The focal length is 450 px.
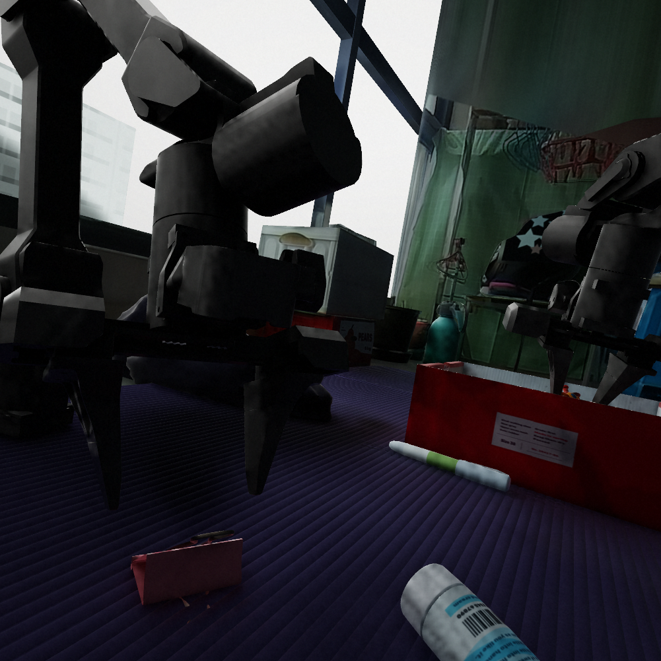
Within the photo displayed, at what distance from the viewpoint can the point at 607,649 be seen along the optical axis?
0.784ft

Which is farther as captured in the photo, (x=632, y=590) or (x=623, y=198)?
(x=623, y=198)

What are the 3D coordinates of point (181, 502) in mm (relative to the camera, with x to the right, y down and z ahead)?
(-106, 123, 320)

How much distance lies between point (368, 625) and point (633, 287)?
402 mm

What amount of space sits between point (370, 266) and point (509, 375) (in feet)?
2.390

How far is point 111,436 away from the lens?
0.217m

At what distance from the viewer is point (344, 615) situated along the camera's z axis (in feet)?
0.759

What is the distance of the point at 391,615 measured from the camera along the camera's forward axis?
0.236 metres

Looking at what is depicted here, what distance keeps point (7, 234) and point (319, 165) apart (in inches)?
28.79

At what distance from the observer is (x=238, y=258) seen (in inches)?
7.70

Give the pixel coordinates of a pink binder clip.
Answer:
(169, 576)

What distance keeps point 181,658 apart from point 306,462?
25.8cm

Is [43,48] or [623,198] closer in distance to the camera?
[43,48]

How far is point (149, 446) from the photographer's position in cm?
42.1

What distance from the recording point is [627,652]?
24.0cm

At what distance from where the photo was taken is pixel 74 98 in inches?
16.38

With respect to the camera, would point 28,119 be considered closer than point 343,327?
Yes

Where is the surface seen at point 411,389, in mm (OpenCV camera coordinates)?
(188, 138, 1049)
